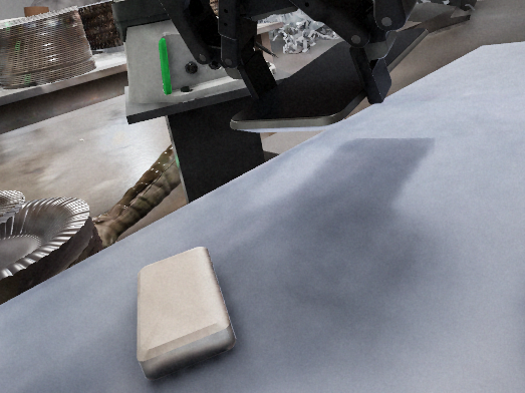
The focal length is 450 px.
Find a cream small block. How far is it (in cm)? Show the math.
Pixel: (172, 325)
Endpoints: (137, 326), (223, 297)
Apparent span = sqrt((223 - 137)^2 + (326 - 297)^2) = 91 px
Real span ≈ 4.1 cm
Depth = focal length * real span / apparent span = 450 * 4.1 / 91 = 20.3 cm
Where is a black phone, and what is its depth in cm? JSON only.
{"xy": [313, 95], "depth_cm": 26.2}
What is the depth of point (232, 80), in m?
0.632
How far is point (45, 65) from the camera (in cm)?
106.0
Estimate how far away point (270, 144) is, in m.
1.375
